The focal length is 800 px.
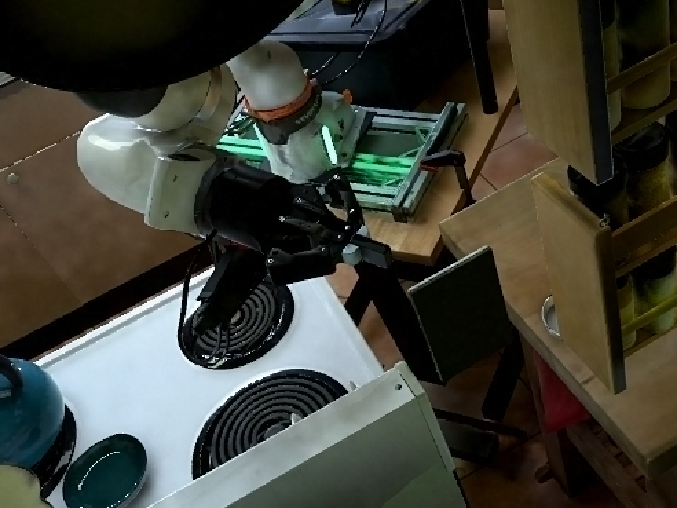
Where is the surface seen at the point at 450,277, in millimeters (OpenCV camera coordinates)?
(83, 17, 587)

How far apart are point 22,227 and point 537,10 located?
217.9 centimetres

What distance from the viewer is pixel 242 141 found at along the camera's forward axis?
5.332 feet

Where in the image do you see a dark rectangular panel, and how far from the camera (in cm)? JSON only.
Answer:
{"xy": [457, 296], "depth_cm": 60.2}

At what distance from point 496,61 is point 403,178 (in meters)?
0.388

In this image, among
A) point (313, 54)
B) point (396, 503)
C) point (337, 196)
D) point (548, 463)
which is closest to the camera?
point (337, 196)

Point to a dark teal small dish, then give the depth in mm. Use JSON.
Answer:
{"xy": [114, 467], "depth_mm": 1169}

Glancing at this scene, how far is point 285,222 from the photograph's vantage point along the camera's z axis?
2.390 feet

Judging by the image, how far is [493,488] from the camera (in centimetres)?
190.9

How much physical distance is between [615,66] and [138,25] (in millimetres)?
335

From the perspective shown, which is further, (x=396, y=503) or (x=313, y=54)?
(x=313, y=54)

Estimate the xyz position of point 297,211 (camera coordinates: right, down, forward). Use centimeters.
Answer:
(-3.7, -3.9, 74.3)

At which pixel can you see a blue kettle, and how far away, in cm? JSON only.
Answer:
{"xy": [3, 434], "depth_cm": 115.6}

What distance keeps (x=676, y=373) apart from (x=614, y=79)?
56.0 centimetres

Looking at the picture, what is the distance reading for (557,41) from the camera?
53.8 centimetres

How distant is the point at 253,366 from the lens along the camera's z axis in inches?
48.34

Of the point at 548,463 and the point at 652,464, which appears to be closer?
the point at 652,464

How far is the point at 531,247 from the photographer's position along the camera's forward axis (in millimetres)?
1216

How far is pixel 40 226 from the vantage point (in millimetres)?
2460

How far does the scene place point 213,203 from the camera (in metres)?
0.751
